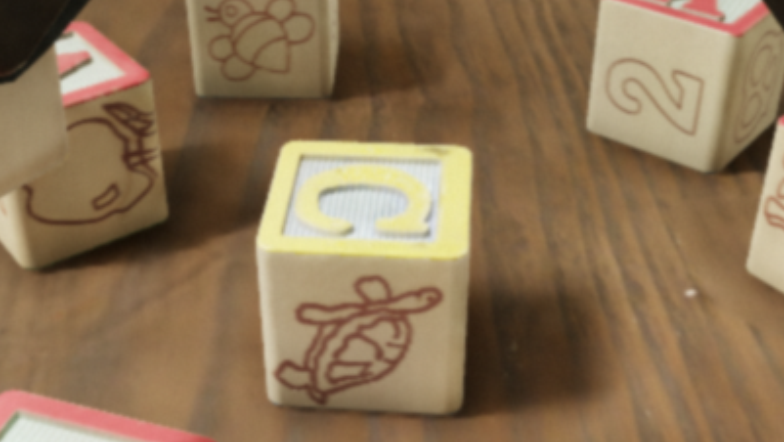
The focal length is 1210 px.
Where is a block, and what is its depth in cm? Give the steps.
Pixel: (356, 282)
Edges: (357, 410), (366, 143)
Span in the image = √((366 - 357)² + (410 - 143)²) = 267 px
True span ≈ 4.1 cm
Depth = focal length · true span / span in the image = 1210 · 4.1 / 267 = 18.6 cm
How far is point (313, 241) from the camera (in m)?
0.170
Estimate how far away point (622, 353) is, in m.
0.196
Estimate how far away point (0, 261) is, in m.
0.220
